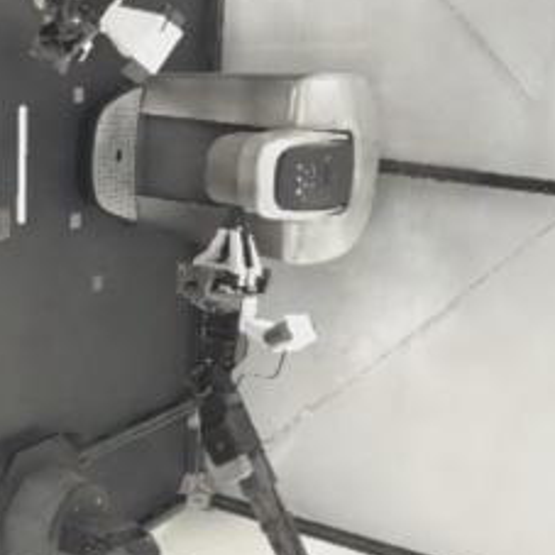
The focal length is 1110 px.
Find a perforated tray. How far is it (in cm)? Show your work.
Location: (121, 191)
Edges: (113, 212), (118, 98)
Apparent size = √((118 − 113)² + (212 − 98)²) = 114 px
True size ≈ 15.6 cm
Depth = focal length × true size / apparent size = 1110 × 15.6 / 114 = 151.9 cm
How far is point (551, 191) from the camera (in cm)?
147.2
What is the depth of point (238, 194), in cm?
137.0
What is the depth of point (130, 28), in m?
1.21
